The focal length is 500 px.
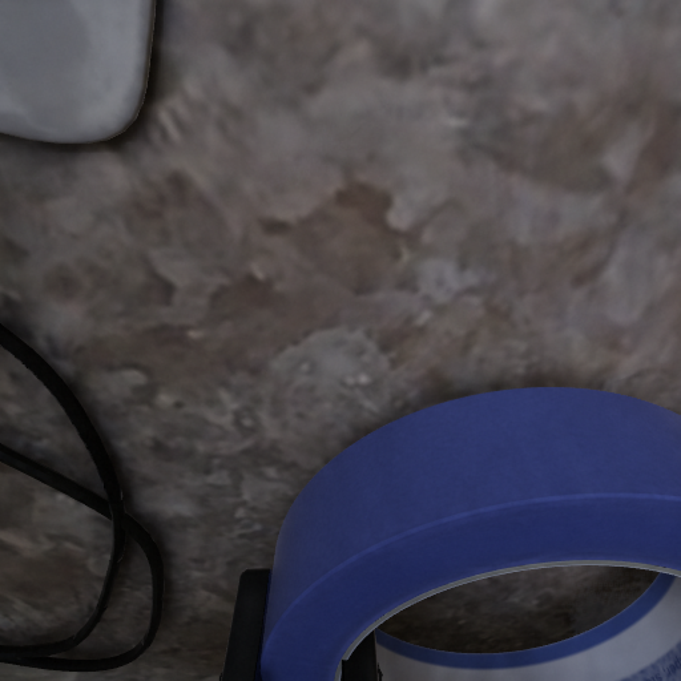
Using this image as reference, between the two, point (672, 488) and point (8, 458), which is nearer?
point (672, 488)

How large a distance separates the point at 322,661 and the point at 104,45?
11.0 centimetres

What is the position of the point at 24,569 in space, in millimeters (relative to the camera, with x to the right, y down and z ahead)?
(-94, 68, 148)

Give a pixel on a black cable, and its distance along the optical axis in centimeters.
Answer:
[28, 652], 16.2 centimeters

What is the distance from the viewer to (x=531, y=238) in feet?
0.32

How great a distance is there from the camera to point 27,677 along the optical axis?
180 mm

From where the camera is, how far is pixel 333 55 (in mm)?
81

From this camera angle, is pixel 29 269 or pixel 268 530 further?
pixel 268 530

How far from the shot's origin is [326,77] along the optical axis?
8.2 cm

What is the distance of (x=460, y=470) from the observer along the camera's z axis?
0.254 feet

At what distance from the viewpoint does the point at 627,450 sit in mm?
77

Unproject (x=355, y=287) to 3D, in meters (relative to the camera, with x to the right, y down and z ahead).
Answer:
(0.003, -0.011, 0.102)

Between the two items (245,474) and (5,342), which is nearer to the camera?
(5,342)

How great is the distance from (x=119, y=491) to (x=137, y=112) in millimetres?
90

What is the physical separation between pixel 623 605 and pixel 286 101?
0.18 meters

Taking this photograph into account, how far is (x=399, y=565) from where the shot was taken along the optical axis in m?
0.08

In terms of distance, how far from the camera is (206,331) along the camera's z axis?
0.351ft

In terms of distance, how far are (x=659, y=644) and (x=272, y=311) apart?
11.8 centimetres
